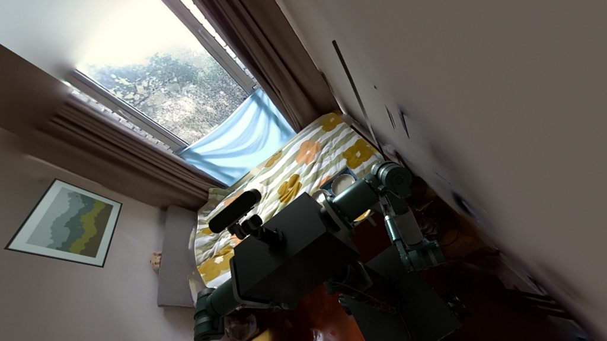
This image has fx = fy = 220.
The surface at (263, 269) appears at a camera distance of 0.63 metres.
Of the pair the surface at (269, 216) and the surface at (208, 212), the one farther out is the surface at (208, 212).
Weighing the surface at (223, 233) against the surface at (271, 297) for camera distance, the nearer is the surface at (271, 297).
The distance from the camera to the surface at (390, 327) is 1.39 metres.
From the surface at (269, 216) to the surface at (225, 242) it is 0.50 metres.
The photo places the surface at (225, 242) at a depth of 2.15 metres.
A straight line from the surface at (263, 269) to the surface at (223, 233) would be 1.76 metres long.
